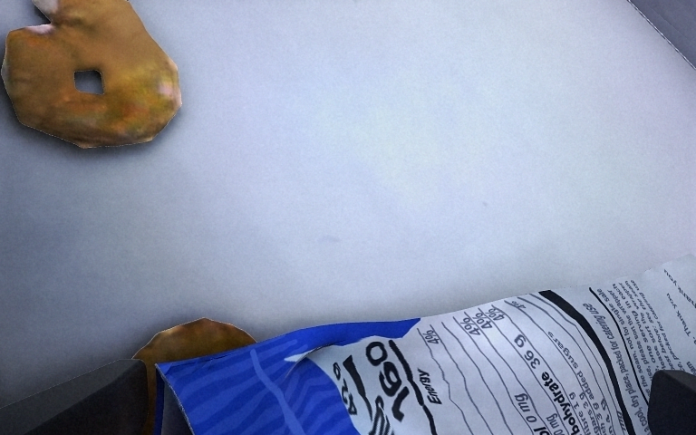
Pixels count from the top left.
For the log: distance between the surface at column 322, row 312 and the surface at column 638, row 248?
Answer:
Measured in 3D, the distance from the surface at column 322, row 312 to the surface at column 638, row 248 is 14.6 centimeters.
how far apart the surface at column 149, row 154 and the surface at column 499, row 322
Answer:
The surface at column 499, row 322 lies at a distance from the surface at column 149, row 154 of about 8.8 centimeters.
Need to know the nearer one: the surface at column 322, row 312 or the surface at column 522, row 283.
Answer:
From the camera's viewpoint, the closer of the surface at column 322, row 312 and the surface at column 522, row 283 is the surface at column 322, row 312.
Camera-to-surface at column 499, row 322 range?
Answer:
The distance between the lens and the surface at column 499, row 322 is 14.9 centimeters.
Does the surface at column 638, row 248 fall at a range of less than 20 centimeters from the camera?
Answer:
nope
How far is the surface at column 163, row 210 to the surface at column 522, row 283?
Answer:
The distance from the surface at column 163, row 210 to the surface at column 522, row 283 is 11.0 centimeters.
